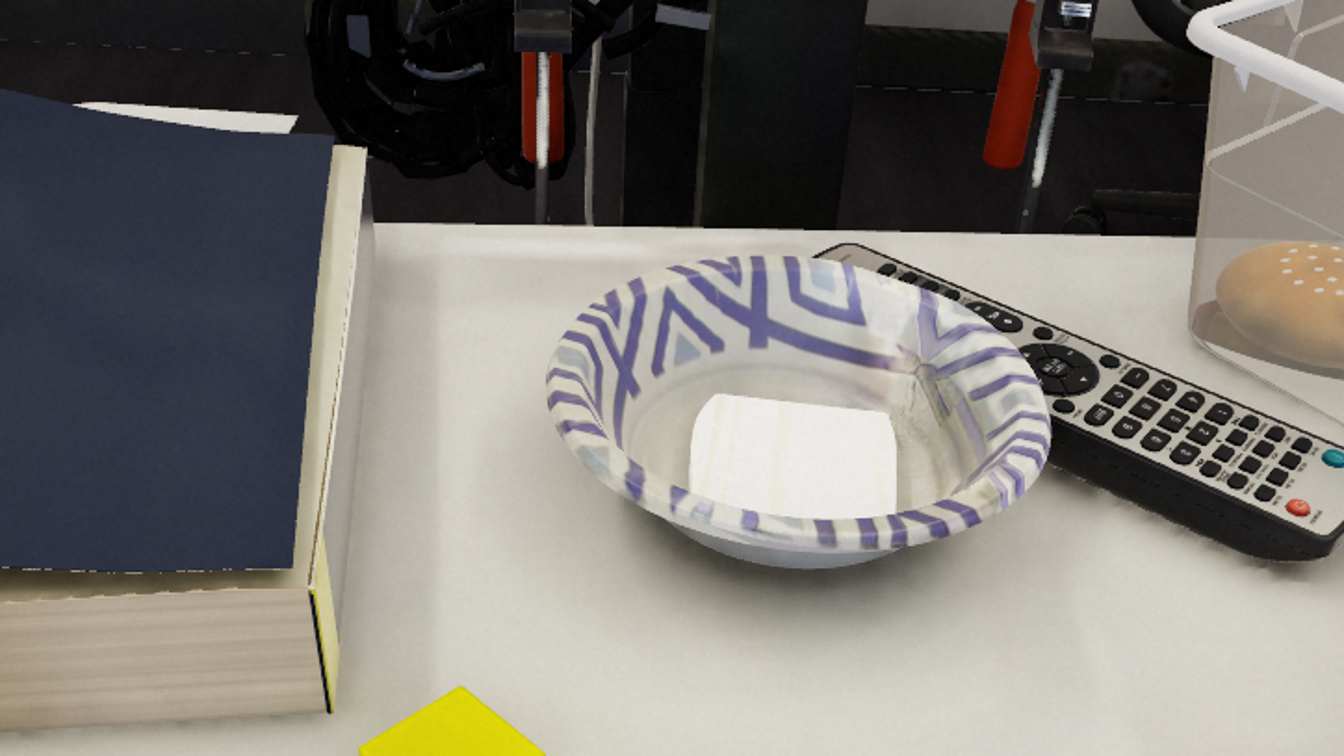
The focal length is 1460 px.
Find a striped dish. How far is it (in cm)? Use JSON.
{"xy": [737, 340], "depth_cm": 48.5}
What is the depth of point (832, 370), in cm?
48.9
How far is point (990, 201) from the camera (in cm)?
226.4
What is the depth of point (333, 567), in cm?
38.2
